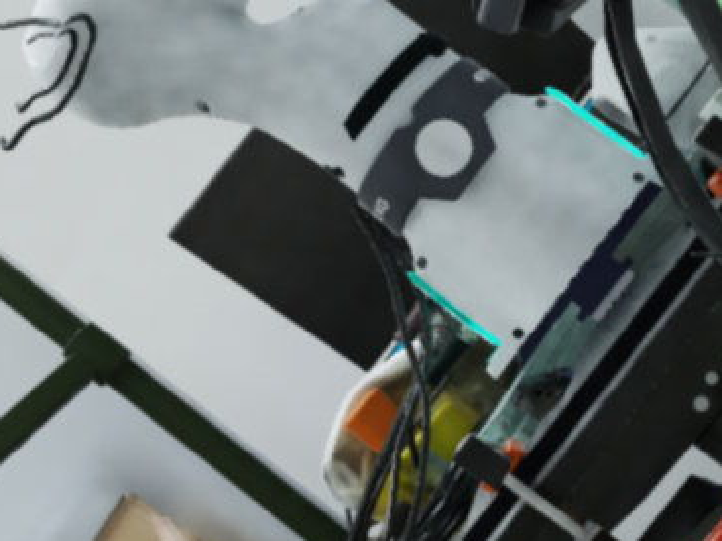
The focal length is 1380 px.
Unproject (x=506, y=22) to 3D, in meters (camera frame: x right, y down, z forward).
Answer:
(0.033, -0.057, 0.316)

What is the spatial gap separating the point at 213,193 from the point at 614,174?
480 mm

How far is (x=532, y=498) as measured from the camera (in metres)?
0.675

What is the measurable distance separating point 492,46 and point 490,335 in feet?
1.562

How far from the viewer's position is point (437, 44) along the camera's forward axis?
0.860 m

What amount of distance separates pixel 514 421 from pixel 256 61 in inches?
10.59

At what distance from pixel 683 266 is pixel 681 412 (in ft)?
0.291

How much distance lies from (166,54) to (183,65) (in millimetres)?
13

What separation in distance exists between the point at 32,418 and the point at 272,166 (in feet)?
0.963

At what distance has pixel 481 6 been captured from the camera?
318 millimetres

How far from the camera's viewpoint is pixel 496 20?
316mm

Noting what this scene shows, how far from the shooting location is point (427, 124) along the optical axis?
2.734 feet

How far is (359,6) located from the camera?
2.824 ft

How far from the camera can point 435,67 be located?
853 millimetres

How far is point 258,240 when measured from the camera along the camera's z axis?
4.115 feet

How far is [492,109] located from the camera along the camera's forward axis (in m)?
0.849

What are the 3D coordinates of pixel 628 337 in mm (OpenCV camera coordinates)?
(143, 36, 727)

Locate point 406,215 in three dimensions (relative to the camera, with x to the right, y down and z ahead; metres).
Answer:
(0.028, -0.034, 0.857)
